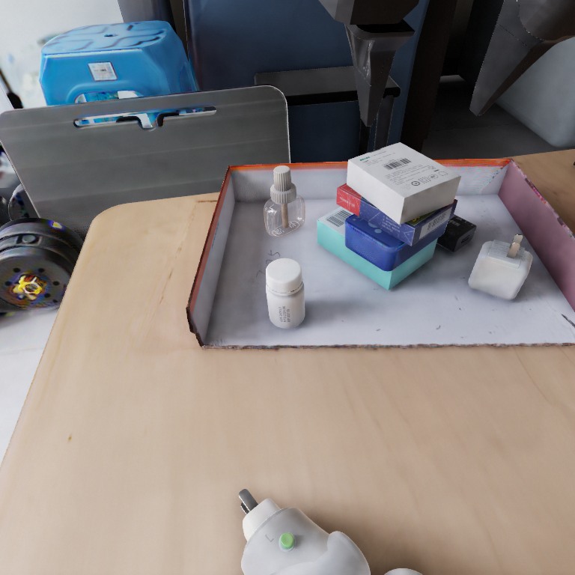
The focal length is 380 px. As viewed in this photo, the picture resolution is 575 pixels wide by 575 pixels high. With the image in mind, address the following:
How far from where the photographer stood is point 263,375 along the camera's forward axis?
1.022ft

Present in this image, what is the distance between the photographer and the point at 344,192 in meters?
0.351

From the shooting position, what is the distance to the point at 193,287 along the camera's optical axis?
31.3 centimetres

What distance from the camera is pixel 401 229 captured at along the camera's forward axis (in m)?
0.318

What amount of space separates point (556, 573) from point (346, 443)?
0.132 metres

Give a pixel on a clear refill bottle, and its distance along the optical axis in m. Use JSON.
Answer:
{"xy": [275, 219], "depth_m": 0.408}

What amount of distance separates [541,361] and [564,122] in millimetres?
1363

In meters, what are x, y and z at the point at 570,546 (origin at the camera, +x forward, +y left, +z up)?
(0.222, -0.164, -0.150)

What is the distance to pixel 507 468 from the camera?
0.831 feet

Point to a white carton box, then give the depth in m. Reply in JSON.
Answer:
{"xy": [403, 189], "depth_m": 0.301}

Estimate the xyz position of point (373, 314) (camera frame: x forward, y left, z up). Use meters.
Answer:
(0.348, -0.079, -0.024)

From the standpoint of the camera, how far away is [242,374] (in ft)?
1.027

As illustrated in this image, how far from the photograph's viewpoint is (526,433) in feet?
0.882

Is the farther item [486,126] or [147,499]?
[486,126]

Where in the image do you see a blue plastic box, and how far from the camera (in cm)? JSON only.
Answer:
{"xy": [359, 233], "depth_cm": 34.1}

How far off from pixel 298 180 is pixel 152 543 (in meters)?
0.382

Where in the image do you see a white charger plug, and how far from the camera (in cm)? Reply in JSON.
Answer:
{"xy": [494, 262], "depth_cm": 33.1}

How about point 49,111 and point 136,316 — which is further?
point 49,111

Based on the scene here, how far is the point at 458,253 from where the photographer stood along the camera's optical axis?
40.0 cm

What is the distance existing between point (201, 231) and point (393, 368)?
0.883ft

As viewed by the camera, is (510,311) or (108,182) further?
(108,182)
